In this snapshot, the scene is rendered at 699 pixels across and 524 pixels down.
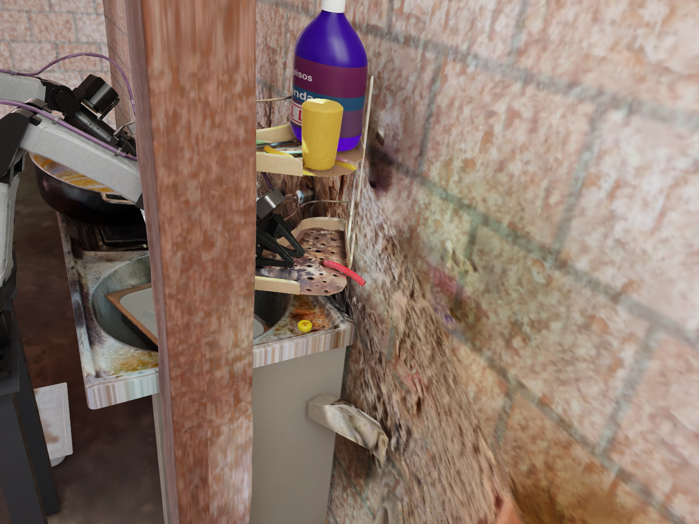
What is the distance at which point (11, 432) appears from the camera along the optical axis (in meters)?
1.065

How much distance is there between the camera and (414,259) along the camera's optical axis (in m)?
0.946

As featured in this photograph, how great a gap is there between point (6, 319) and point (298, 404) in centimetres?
60.8

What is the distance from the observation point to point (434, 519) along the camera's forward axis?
40.38 inches

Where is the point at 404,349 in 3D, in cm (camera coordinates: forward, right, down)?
(102.0, 10.3, 16.4)

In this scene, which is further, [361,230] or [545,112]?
[361,230]

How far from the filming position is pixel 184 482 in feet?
3.099

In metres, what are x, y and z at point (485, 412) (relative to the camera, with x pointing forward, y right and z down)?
(0.847, 0.211, 0.233)

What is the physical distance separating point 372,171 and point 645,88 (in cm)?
53.6

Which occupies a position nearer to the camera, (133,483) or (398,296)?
(398,296)

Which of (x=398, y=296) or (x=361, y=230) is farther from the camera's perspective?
(x=361, y=230)

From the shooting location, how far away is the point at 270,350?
3.592 feet

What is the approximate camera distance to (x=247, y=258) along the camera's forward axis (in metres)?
0.767

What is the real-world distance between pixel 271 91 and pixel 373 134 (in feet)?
1.685

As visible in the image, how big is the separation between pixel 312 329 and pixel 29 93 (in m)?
0.767

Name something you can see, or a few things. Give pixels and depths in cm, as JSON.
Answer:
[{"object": "yellow container", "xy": [316, 127], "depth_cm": 79.7}]

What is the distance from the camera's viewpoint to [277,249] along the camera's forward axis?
0.888 m

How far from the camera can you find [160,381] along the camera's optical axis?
93.6cm
